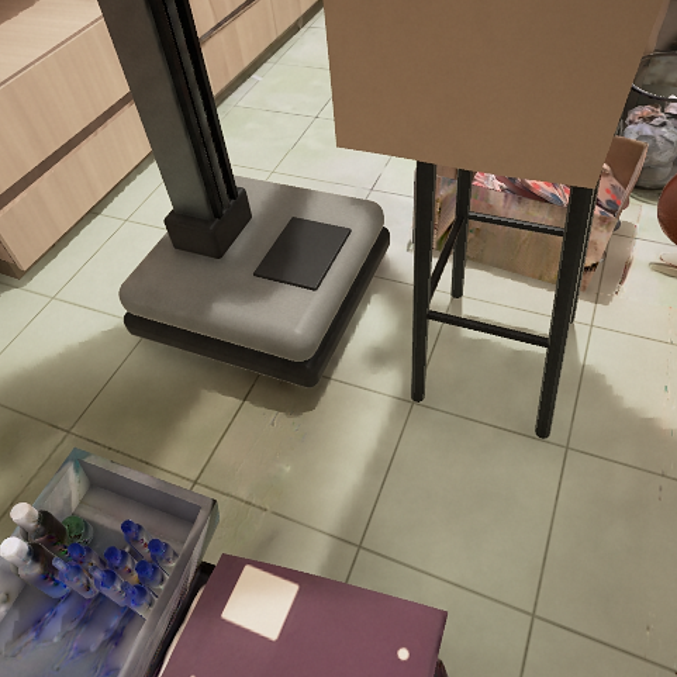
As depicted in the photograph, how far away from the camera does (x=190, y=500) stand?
0.720 m

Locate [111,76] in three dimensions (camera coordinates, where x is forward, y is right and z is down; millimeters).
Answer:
(1618, -629, -728)

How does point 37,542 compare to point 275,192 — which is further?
point 275,192

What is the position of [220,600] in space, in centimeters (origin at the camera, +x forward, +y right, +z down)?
(63.5, -12.7, 28.1)

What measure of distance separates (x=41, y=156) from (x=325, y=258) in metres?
0.815

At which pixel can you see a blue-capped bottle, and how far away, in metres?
(80, 586), 0.671 metres

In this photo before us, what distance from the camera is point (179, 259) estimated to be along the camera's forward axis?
1302 millimetres

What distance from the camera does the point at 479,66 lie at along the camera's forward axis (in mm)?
558

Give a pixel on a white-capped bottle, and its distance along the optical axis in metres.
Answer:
(31, 562), 0.641 metres

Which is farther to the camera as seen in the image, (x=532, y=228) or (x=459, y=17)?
(x=532, y=228)

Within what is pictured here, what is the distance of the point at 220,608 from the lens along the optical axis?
62.9 centimetres

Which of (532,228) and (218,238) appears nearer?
(532,228)

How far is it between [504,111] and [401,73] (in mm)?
111

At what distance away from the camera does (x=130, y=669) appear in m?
0.604

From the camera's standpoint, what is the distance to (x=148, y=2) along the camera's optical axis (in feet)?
3.006

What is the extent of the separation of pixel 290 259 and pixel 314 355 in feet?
0.713

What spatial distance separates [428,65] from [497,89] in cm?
7.2

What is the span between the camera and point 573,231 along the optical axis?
0.809 metres

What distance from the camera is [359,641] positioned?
59.3 cm
